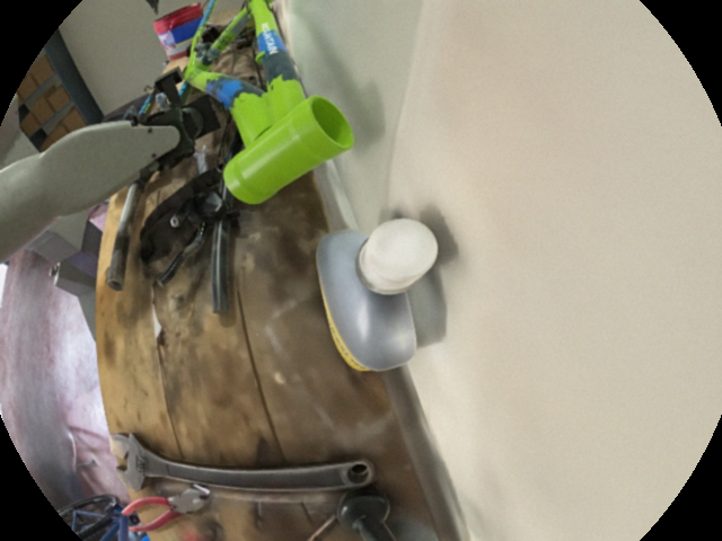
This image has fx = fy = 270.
Question: From where the camera sits, does the dark bicycle component at (205,212) lie nearer than point (265,124)?
Answer: No.

Question: How far away from the viewer does point (345,338) sit? Use a full sentence.
Answer: Point (345,338) appears at a camera distance of 7.4 inches.

Question: Is point (252,127) more than 20 inches from where the picture was taken?
Answer: No.

Question: Which one is more in the foreground, the dark grey adjustable wrench at (319,476) or point (407,274)? Use a full sentence.
Answer: In the depth comparison of the dark grey adjustable wrench at (319,476) and point (407,274), the closer one is point (407,274).

Question: depth of point (229,220)
Use a full sentence.
Answer: Looking through the camera, point (229,220) is about 13.3 inches away.

